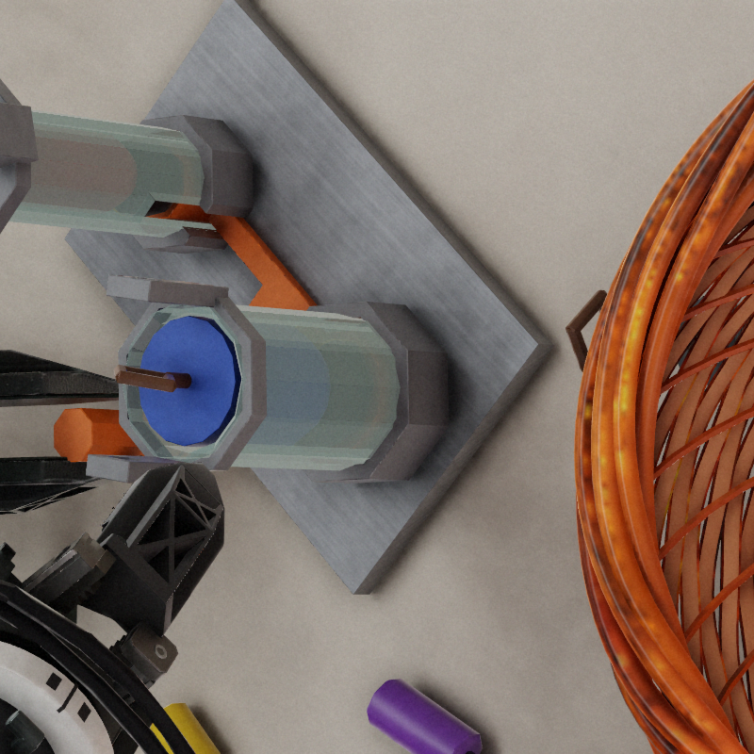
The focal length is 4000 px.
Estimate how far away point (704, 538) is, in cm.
105.3
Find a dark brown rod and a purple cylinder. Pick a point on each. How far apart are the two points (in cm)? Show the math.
Dark brown rod: pixel (595, 304), depth ~ 107.6 cm
Purple cylinder: pixel (451, 736), depth ~ 116.1 cm
Difference across the image ~ 12.9 cm
Depth difference = 116.1 - 107.6 = 8.5 cm
Distance = sqrt(difference across the image**2 + depth difference**2) = sqrt(12.9**2 + 8.5**2) = 15.4 cm
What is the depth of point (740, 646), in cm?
111.7
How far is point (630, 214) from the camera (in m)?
1.146
